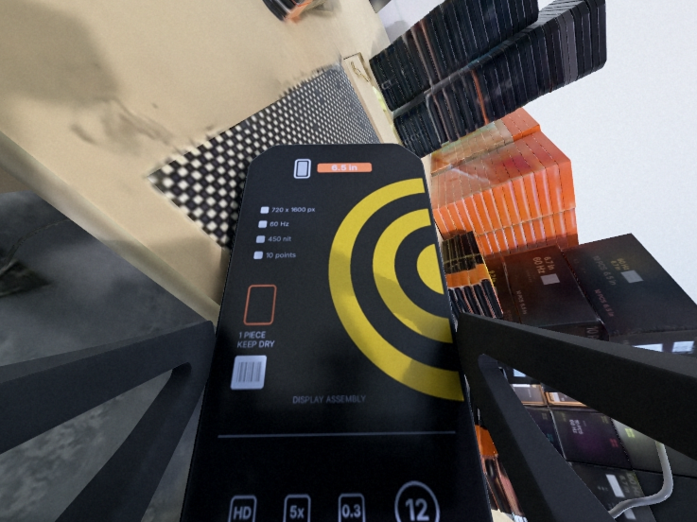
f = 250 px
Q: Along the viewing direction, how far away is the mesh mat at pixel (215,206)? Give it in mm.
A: 112 mm.
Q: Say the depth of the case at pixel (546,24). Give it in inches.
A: 12.8 in.
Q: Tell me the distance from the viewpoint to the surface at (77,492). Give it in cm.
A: 50.2 cm.
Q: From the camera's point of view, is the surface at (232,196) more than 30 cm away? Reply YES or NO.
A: NO.
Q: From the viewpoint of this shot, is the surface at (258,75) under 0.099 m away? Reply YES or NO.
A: NO.
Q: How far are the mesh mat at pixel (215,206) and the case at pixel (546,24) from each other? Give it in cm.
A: 47.2 cm.
